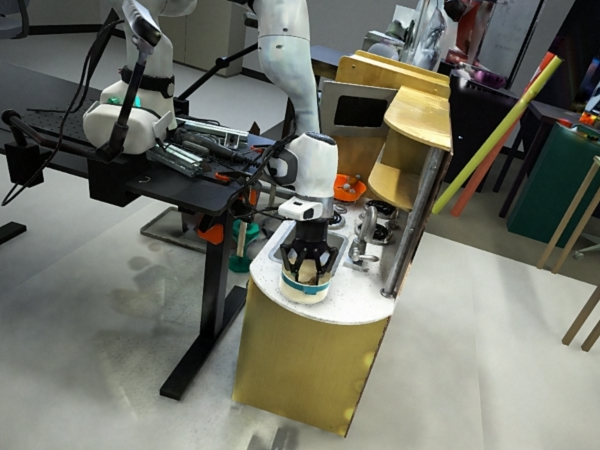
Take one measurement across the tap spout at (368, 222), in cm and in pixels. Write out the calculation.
Physical span ~ 9.0 cm
Opposite edges: (364, 239), (374, 206)
Span in pixels = sqrt((374 - 364)**2 + (239 - 206)**2) = 34 px
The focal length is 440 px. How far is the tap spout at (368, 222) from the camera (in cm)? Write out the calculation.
Depth = focal length * physical span / span in pixels = 440 * 9.0 / 34 = 116.5 cm
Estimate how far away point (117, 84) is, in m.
1.18
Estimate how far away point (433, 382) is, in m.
1.74
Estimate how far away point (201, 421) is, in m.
1.35
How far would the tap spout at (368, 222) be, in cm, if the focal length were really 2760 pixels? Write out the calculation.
Depth = focal length * physical span / span in pixels = 2760 * 9.0 / 34 = 730.6 cm
